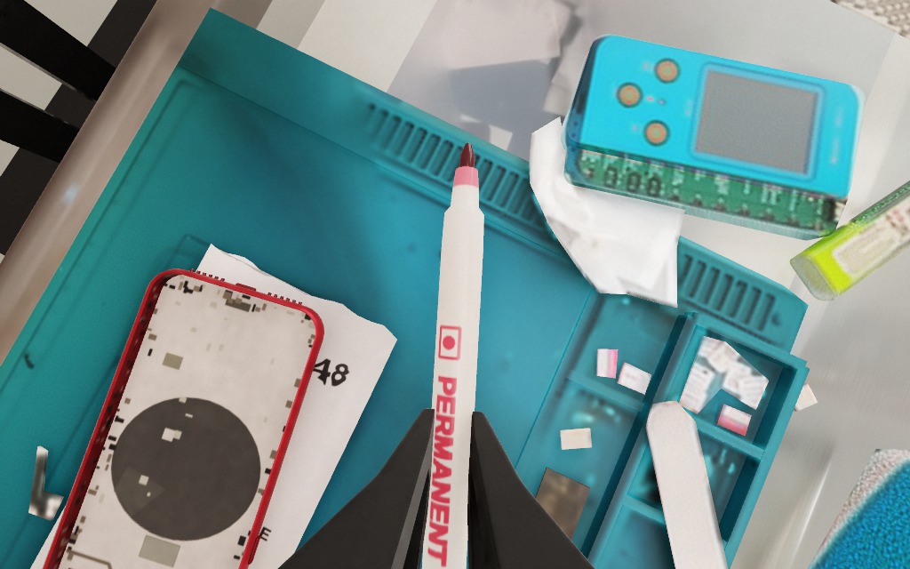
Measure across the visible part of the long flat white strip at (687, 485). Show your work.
Real size ≈ 2.0 cm
Opposite edges: (659, 492), (708, 481)
Size in pixels = √((708 − 659)² + (492 − 481)²) = 50 px
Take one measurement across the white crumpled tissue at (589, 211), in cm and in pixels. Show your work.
Real size ≈ 7.6 cm
Opposite edges: (529, 167), (677, 277)
Size in pixels = √((677 − 529)² + (277 − 167)²) = 184 px
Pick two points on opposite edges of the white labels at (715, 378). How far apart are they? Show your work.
Real size ≈ 3.1 cm
Opposite edges: (690, 370), (761, 395)
Size in pixels = √((761 − 690)² + (395 − 370)²) = 75 px
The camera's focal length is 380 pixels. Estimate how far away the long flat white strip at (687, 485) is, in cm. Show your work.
Distance = focal length × real size / size in pixels = 380 × 2.0 / 50 = 15.2 cm
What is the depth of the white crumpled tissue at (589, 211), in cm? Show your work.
Distance = focal length × real size / size in pixels = 380 × 7.6 / 184 = 15.7 cm
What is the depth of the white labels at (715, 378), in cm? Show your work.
Distance = focal length × real size / size in pixels = 380 × 3.1 / 75 = 15.7 cm
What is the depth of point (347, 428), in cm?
15.5
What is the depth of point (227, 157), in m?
0.169
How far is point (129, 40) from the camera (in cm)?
75.6
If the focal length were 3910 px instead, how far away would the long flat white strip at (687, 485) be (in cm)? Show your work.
Distance = focal length × real size / size in pixels = 3910 × 2.0 / 50 = 156.4 cm
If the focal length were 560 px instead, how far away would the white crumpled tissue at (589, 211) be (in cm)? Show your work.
Distance = focal length × real size / size in pixels = 560 × 7.6 / 184 = 23.1 cm
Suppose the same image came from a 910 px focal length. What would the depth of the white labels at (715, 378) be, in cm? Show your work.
Distance = focal length × real size / size in pixels = 910 × 3.1 / 75 = 37.6 cm
